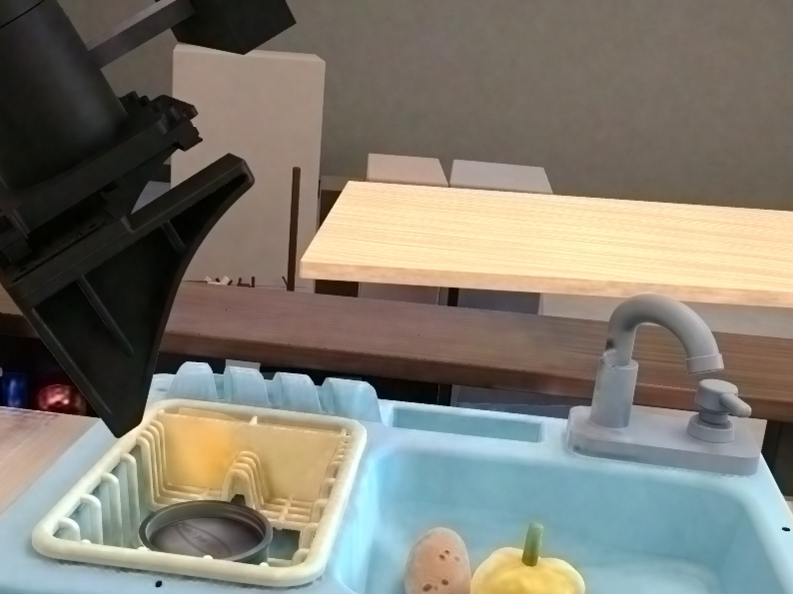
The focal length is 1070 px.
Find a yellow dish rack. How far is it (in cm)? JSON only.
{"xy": [252, 449], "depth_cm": 61.6}
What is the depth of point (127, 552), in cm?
46.4
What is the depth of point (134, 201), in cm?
49.5
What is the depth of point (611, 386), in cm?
63.1
